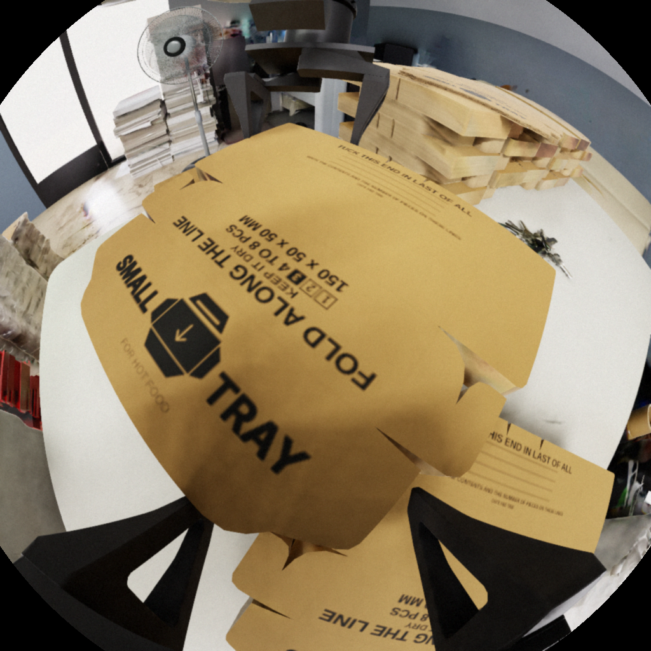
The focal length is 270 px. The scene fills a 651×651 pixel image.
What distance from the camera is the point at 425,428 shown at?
0.291 ft

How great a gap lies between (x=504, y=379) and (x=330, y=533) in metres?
0.094

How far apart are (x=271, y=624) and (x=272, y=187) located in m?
0.250

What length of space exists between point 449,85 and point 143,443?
48.9 cm

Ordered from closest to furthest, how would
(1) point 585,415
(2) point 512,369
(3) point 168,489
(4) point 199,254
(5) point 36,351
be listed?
(2) point 512,369 → (4) point 199,254 → (3) point 168,489 → (1) point 585,415 → (5) point 36,351

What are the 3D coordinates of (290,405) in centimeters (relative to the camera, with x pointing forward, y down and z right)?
(9.1, 2.8, -1.2)

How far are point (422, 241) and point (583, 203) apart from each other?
2.399ft

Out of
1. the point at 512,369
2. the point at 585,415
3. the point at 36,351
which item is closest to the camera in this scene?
the point at 512,369

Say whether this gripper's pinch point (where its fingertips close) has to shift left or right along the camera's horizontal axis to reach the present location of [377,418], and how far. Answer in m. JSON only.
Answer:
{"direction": "right", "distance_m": 0.025}

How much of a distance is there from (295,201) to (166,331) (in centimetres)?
9.7

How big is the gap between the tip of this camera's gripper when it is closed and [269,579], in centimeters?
6.0

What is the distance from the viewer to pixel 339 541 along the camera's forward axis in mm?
69

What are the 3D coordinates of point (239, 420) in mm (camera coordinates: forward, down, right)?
(87, 33, -30)

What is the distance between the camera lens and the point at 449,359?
0.102 m

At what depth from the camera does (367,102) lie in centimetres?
15.5

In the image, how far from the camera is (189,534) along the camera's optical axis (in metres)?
0.073

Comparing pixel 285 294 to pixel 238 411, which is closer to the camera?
pixel 238 411

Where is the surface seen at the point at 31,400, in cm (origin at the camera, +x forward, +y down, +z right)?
(55.5, 28.5, -111.1)

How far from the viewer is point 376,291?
11.5cm

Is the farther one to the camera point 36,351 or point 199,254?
point 36,351

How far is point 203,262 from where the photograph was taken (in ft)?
0.390

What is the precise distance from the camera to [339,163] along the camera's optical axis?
165mm

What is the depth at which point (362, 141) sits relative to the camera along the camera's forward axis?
1.183 ft

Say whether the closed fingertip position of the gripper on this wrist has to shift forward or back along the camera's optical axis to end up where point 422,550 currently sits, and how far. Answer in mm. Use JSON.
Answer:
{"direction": "back", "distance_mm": 23}

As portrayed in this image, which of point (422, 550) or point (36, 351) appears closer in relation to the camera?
point (422, 550)

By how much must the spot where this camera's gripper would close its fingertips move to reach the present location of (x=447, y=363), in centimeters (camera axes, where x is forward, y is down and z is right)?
(0.9, -5.7, 5.6)

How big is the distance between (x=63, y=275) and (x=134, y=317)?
0.327m
